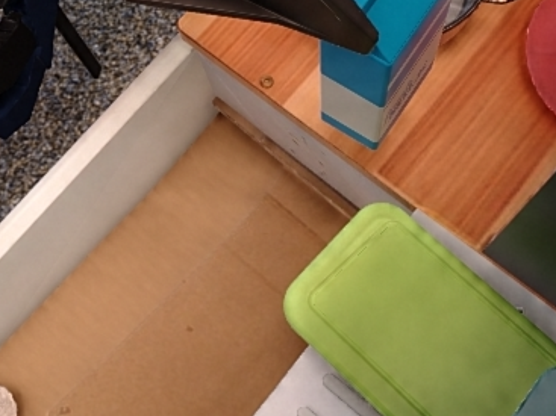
From the lens, pixel x=493, y=23 is about 388 millimeters away.
The estimated distance from pixel x=105, y=61 to the green tray at x=376, y=271 is 725 millimeters.
The estimated depth of the green tray at x=376, y=271 from the camera is 351 millimeters.
Given pixel x=105, y=61 and pixel x=146, y=369, the farther one from the lens is pixel x=105, y=61.
